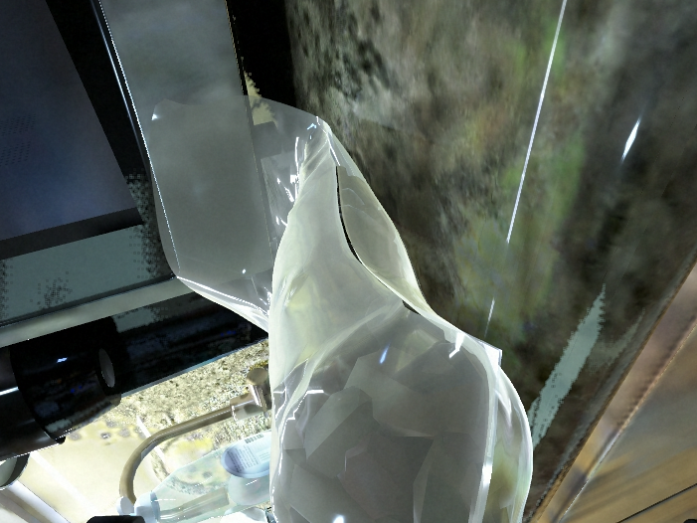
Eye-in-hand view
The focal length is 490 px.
### What's the depth to the clear plastic bottle near (246, 470)? No need to be exact.
Somewhere near 54 centimetres.

### Distance, the clear plastic bottle near (246, 470) to pixel (146, 501)? No need to be exact.
11 centimetres

### What is the Euclidean distance between pixel (657, 494) and pixel (529, 150)? No need to be exact.
It's about 48 centimetres.

### What's the range from the camera to pixel (657, 494)? No need to be exact.
Pixel (657, 494) sits about 44 centimetres away.

